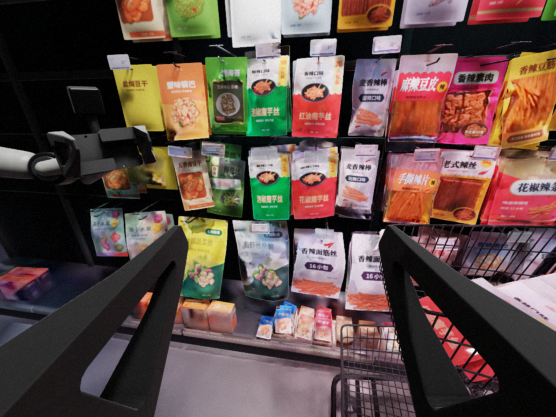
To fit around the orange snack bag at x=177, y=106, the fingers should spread 16.9 centimeters.
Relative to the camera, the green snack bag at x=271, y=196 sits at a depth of 99.4 centimeters.
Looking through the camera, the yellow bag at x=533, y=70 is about 74.8 centimeters away.
